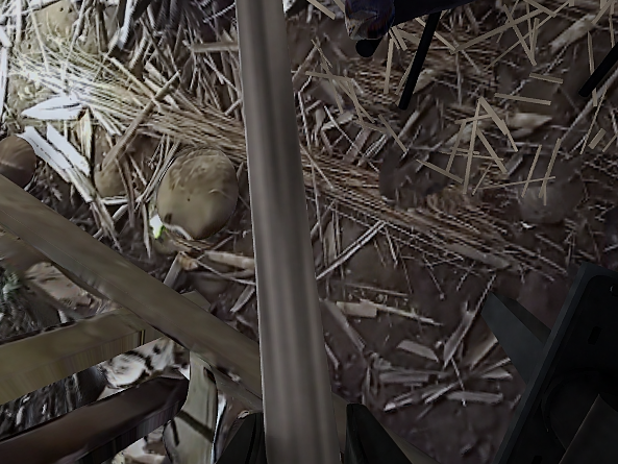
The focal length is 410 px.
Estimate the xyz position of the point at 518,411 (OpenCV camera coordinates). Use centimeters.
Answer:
(17.1, 14.7, 33.2)

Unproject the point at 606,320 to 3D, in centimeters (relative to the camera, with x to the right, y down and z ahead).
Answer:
(21.9, 6.5, 30.0)

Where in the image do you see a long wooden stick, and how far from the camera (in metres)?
(293, 368), 0.080 metres

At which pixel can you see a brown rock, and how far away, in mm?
(212, 196), 709 mm

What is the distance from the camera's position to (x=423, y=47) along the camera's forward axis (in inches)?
23.55

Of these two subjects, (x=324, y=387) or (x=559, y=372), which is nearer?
(x=324, y=387)

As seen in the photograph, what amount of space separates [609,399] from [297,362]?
0.223m

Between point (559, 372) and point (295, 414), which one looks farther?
point (559, 372)

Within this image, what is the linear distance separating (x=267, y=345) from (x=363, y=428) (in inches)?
0.97

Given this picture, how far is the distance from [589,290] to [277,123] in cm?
31.6

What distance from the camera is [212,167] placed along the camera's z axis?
707 millimetres

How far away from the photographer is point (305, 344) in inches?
3.20

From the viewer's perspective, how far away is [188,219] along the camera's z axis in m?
0.734

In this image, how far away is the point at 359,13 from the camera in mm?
281

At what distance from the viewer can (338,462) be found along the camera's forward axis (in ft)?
0.269

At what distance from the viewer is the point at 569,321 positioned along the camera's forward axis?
31.5 cm

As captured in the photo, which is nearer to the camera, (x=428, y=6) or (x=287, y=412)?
(x=287, y=412)

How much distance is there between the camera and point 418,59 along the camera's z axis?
0.614 meters

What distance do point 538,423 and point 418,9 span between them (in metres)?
0.328
